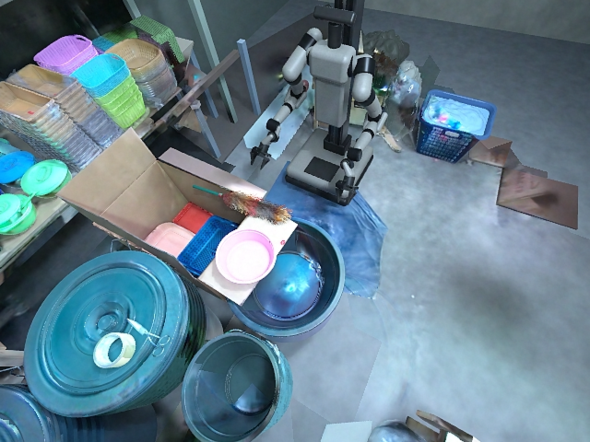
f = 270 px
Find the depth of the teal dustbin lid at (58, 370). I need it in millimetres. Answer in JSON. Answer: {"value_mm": 806}
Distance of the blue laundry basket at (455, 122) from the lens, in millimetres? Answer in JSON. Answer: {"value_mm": 1752}
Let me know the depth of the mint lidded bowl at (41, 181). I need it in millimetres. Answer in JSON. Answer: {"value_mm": 1188}
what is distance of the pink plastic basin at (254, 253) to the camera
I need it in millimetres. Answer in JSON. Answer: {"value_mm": 1173}
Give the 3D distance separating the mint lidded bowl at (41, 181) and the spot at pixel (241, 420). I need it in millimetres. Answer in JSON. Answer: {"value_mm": 1338}
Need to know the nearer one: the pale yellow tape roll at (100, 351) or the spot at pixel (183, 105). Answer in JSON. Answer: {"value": "pale yellow tape roll at (100, 351)"}
